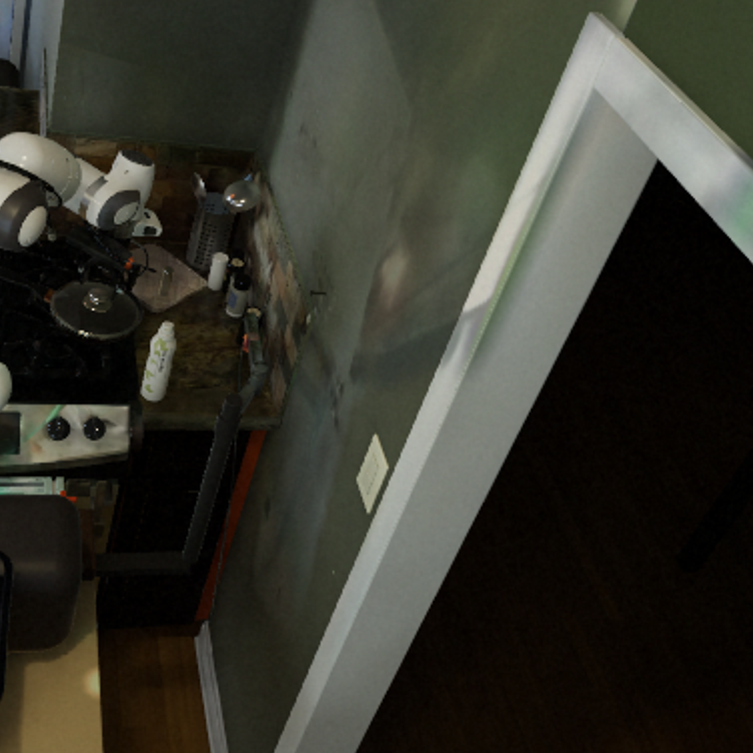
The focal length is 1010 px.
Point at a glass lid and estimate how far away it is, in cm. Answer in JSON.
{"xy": [107, 321], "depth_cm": 217.9}
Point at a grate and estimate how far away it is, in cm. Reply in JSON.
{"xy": [7, 311], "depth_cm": 220.1}
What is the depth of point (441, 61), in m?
1.587
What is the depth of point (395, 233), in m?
1.713
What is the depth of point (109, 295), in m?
2.207
